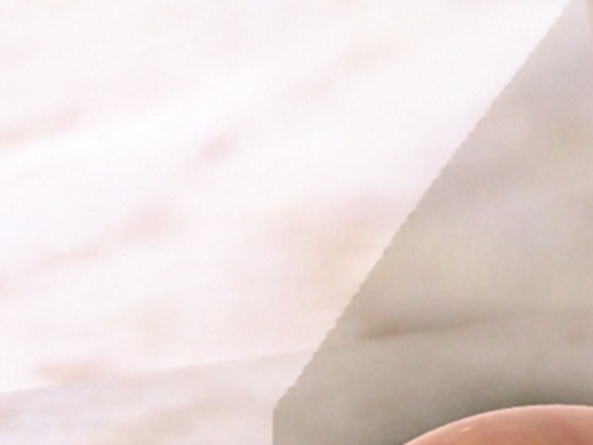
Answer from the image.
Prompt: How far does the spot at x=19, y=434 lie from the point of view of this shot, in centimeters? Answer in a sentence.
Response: The estimated depth of the spot at x=19, y=434 from the camera is 17cm.

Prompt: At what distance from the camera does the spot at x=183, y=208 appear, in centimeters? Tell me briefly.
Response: The spot at x=183, y=208 is at a depth of 17cm.

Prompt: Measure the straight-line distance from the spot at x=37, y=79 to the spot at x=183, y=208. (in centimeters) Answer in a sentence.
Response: The real-world distance between the spot at x=37, y=79 and the spot at x=183, y=208 is approximately 2cm.

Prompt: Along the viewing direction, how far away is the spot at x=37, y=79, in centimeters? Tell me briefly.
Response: The spot at x=37, y=79 lies at roughly 17cm from the camera.

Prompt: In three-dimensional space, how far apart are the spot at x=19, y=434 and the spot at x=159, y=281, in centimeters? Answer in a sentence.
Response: distance from the spot at x=19, y=434 to the spot at x=159, y=281 is roughly 2cm

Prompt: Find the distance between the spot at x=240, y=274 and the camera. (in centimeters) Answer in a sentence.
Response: As far as I can tell, the spot at x=240, y=274 is 17cm from the camera.

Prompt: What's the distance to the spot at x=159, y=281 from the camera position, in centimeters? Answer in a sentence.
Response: Looking through the camera, the spot at x=159, y=281 is about 17cm away.

